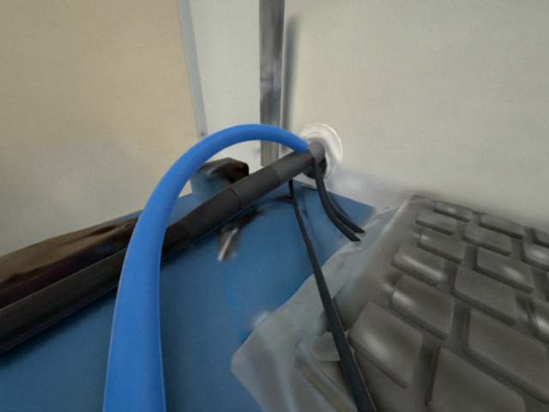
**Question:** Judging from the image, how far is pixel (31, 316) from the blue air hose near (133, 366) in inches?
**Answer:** about 2.1 inches

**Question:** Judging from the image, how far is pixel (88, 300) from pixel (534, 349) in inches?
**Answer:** about 5.5 inches

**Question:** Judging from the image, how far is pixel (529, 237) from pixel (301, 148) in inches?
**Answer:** about 5.0 inches

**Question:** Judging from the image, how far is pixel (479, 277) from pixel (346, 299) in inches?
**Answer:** about 2.0 inches

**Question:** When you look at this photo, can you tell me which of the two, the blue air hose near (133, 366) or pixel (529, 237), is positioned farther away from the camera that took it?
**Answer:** pixel (529, 237)

